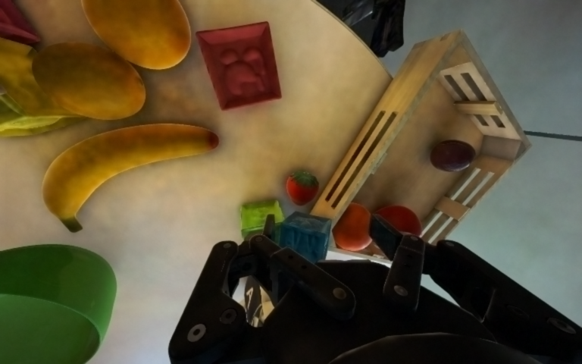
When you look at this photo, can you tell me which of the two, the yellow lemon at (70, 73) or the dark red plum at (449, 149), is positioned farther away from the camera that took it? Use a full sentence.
Of the two, the yellow lemon at (70, 73) and the dark red plum at (449, 149), the farther is the dark red plum.
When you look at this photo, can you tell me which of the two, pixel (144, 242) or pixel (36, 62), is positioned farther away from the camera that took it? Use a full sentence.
Of the two, pixel (144, 242) and pixel (36, 62), the farther is pixel (144, 242).
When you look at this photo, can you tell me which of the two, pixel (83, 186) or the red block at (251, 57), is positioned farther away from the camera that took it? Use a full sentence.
Of the two, pixel (83, 186) and the red block at (251, 57), the farther is pixel (83, 186).
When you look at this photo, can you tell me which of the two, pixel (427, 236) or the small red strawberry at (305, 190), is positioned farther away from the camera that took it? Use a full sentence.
Of the two, pixel (427, 236) and the small red strawberry at (305, 190), the farther is pixel (427, 236).
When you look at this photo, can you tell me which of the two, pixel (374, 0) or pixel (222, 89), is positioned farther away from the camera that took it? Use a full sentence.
Of the two, pixel (374, 0) and pixel (222, 89), the farther is pixel (374, 0).
